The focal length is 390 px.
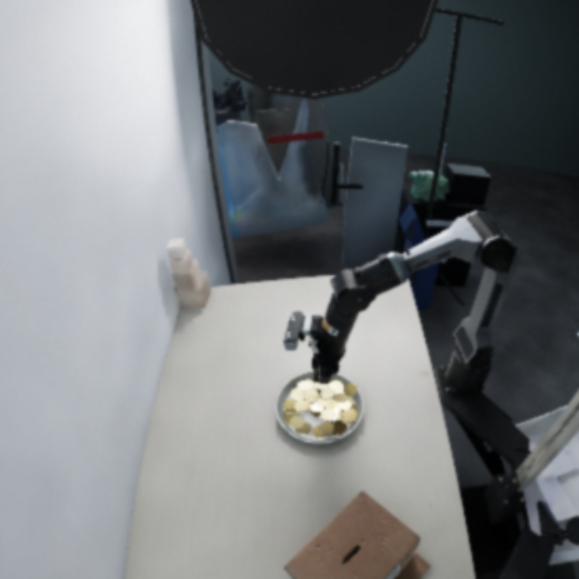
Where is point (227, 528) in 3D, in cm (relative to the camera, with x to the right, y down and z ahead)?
(-13.5, 45.4, 65.2)

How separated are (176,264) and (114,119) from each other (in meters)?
0.432

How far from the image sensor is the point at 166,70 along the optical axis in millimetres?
993

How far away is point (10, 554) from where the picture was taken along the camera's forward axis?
327mm

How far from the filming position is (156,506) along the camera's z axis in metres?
0.694

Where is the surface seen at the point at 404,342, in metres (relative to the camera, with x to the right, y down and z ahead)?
(0.305, 0.138, 0.994)

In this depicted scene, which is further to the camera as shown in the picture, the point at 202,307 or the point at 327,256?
the point at 327,256

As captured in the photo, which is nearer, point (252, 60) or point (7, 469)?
point (7, 469)

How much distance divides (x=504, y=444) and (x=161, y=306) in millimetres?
918

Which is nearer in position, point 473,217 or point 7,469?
point 7,469

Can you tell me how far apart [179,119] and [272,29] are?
39.4 centimetres

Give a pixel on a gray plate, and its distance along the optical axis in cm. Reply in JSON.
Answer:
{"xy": [289, 429], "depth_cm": 81.0}

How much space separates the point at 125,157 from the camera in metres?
0.806

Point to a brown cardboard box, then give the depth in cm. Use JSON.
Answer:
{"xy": [379, 573], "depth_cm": 47.7}

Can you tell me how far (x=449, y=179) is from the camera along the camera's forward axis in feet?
6.505

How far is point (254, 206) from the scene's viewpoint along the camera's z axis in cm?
233.4

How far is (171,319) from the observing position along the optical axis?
1084 millimetres

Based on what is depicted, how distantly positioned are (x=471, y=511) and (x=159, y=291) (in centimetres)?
102.9

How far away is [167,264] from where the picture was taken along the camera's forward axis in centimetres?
107.9
